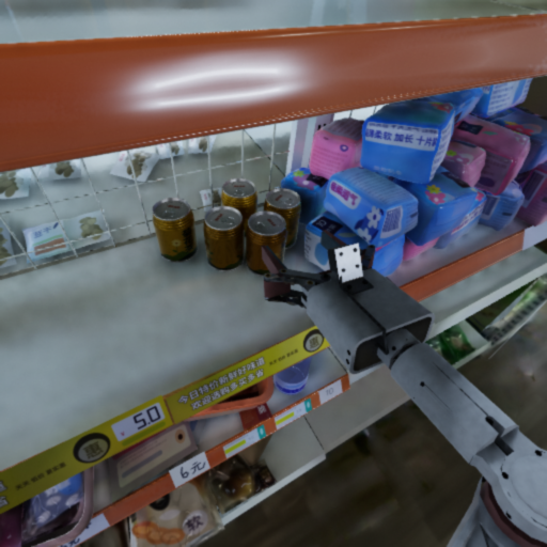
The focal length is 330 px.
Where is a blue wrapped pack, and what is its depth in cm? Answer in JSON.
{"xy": [384, 222], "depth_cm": 46.4}
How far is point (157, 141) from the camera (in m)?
0.156
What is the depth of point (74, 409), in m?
0.393
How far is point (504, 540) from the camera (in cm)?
20.1
